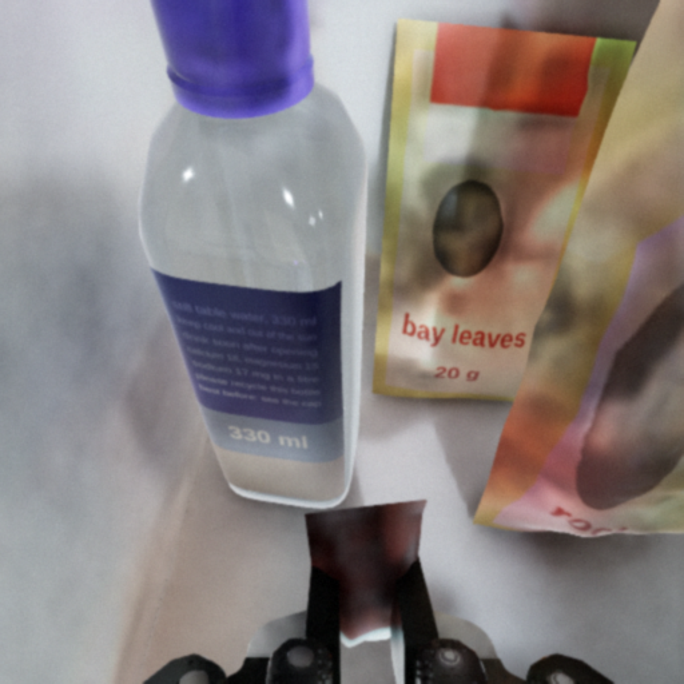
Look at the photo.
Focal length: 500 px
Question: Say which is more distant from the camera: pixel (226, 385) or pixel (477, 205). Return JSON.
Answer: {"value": "pixel (477, 205)"}

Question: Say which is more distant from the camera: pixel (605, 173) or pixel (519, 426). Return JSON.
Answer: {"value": "pixel (519, 426)"}

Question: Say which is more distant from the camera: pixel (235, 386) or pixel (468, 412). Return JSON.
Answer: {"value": "pixel (468, 412)"}

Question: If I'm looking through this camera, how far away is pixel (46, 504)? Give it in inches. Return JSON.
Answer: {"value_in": 4.6}

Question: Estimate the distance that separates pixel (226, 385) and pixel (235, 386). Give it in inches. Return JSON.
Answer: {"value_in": 0.1}

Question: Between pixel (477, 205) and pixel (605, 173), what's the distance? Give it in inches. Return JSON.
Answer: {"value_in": 3.2}

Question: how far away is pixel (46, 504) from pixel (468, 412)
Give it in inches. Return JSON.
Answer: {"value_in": 7.2}

